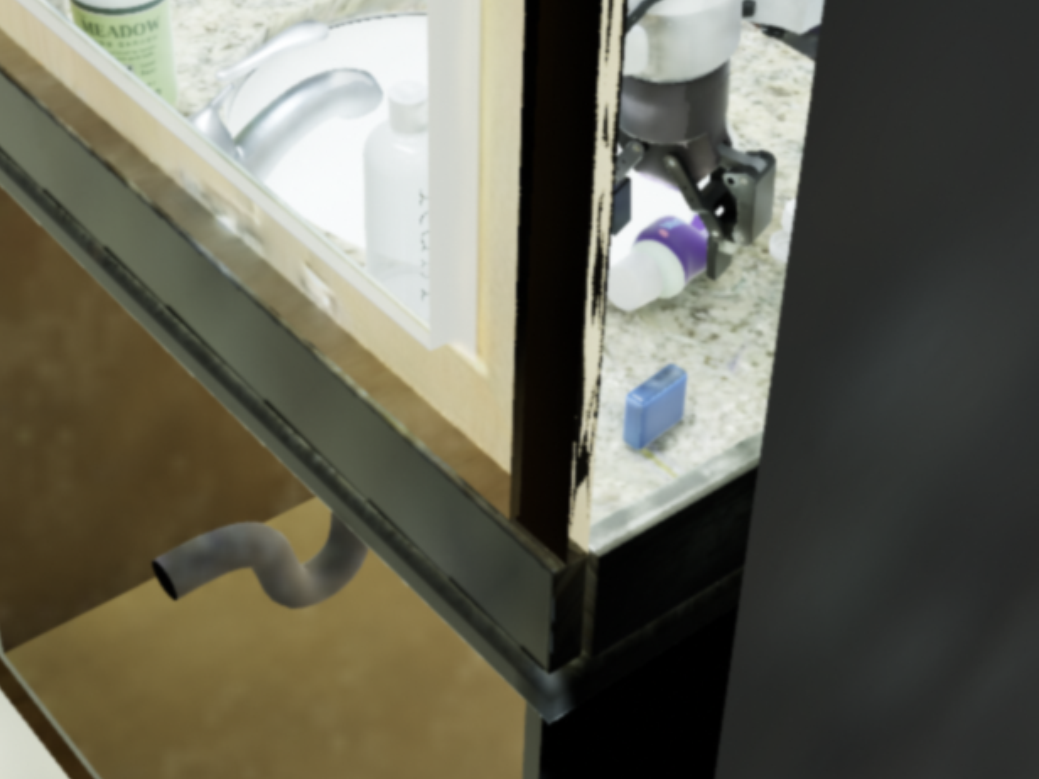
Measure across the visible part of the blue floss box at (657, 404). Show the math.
Actual size ≈ 4.8 cm
Edge pixels: (622, 430), (686, 383)
Apparent size = √((686 - 622)² + (430 - 383)²) = 79 px
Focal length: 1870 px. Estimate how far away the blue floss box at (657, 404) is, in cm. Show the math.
Distance from the camera = focal length · actual size / apparent size = 1870 · 4.8 / 79 = 113.6 cm
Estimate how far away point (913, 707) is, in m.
1.022
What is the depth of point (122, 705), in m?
1.877
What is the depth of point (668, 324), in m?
1.217
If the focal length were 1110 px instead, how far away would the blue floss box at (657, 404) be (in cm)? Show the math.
Distance from the camera = focal length · actual size / apparent size = 1110 · 4.8 / 79 = 67.4 cm
